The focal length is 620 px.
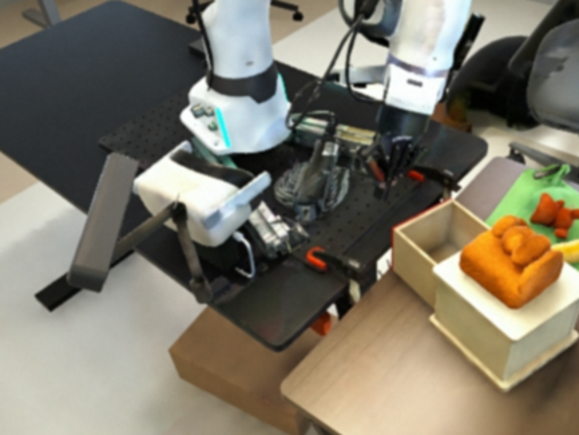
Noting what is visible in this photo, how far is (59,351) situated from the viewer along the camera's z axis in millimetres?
1855

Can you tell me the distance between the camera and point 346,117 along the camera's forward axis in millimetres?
1279

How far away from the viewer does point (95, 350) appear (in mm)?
1842

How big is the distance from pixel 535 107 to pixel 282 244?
965 mm

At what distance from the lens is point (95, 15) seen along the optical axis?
5.794ft

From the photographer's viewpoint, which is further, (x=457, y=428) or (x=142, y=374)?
(x=142, y=374)

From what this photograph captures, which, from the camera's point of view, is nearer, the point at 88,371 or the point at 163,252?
the point at 163,252

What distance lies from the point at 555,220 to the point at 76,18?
1.393 meters

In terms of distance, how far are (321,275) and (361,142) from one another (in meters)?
0.288

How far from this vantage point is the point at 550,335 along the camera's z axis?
79.2cm

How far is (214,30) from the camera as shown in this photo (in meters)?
0.979

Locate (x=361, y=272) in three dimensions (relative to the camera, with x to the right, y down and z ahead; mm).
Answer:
(108, 82, 918)

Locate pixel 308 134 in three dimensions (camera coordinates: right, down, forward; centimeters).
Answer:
(3.6, -15.6, 117.8)

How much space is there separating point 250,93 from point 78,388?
110.5cm

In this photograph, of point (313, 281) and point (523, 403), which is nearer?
point (523, 403)

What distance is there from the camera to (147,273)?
2.053 metres

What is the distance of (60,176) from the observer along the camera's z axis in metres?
1.232
